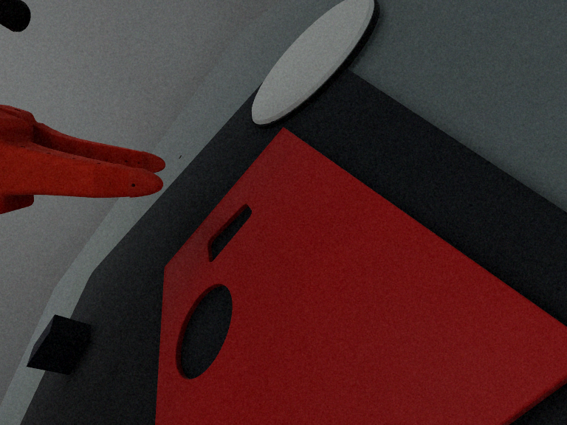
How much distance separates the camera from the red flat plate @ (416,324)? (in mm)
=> 63
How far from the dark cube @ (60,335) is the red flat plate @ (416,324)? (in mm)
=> 260
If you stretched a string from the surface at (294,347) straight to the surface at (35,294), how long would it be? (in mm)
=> 791
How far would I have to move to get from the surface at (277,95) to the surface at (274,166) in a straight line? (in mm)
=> 72
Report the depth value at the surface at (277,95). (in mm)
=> 196
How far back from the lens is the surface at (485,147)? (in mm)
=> 80
